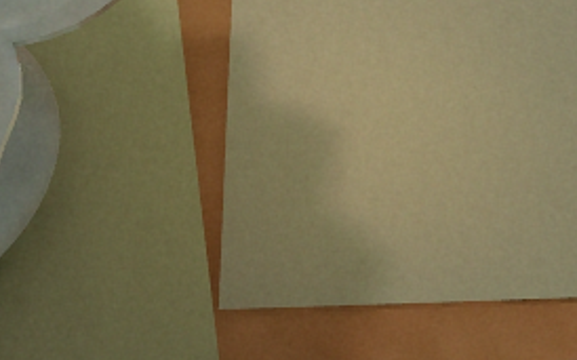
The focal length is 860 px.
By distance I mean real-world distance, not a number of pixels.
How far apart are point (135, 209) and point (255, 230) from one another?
5.3cm

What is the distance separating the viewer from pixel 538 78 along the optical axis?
0.387 meters

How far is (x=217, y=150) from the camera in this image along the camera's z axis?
15.18 inches

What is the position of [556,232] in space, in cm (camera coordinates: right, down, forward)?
(11.1, 2.2, 35.3)

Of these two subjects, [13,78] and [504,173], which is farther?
[504,173]

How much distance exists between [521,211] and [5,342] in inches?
8.49

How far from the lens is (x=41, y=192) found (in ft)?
1.121

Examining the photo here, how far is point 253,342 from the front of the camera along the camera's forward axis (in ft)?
1.132

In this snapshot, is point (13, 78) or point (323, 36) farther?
point (323, 36)

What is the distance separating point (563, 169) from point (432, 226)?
6.3cm

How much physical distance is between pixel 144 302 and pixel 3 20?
19.1 centimetres

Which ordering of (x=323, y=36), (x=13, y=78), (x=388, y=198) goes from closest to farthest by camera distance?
(x=13, y=78) < (x=388, y=198) < (x=323, y=36)

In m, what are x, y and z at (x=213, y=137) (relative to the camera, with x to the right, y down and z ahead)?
(-0.034, -0.019, 0.389)

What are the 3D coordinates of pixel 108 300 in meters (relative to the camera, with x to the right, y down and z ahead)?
(-0.073, 0.048, 0.356)

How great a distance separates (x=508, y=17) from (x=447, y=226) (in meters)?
0.114

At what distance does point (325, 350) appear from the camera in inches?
13.43

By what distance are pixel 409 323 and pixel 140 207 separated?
124 mm

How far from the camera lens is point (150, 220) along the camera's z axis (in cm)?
37.0

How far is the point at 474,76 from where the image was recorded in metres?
0.390

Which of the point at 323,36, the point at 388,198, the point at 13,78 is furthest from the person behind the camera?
the point at 323,36

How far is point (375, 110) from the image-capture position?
0.386 m

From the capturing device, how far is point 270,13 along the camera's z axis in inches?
16.36
